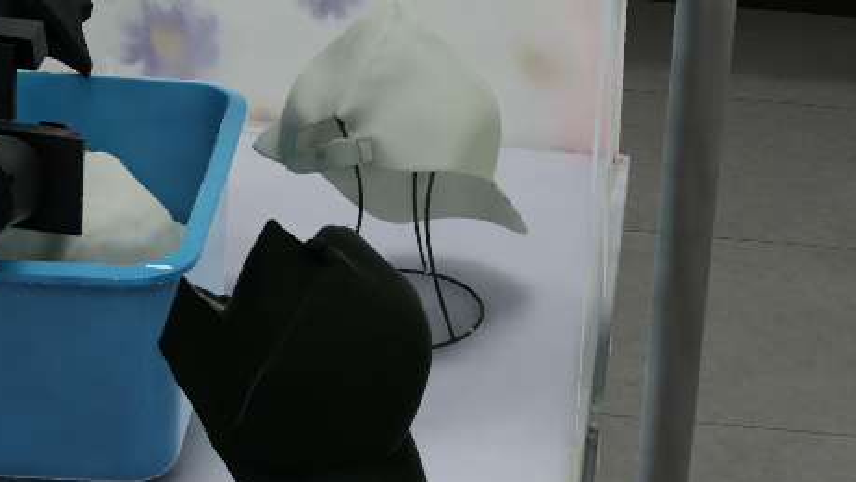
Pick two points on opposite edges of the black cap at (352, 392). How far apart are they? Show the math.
True size ≈ 14.7 cm
Opposite edges: (228, 469), (431, 345)
Size in pixels = √((431 - 228)² + (469 - 345)²) = 238 px
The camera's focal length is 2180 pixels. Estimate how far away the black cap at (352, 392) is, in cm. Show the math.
Distance = focal length × true size / size in pixels = 2180 × 14.7 / 238 = 134.6 cm
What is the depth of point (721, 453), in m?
3.036
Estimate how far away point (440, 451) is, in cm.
160.2
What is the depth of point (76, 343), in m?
1.463
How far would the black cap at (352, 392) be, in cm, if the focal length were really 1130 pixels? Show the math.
Distance = focal length × true size / size in pixels = 1130 × 14.7 / 238 = 69.8 cm
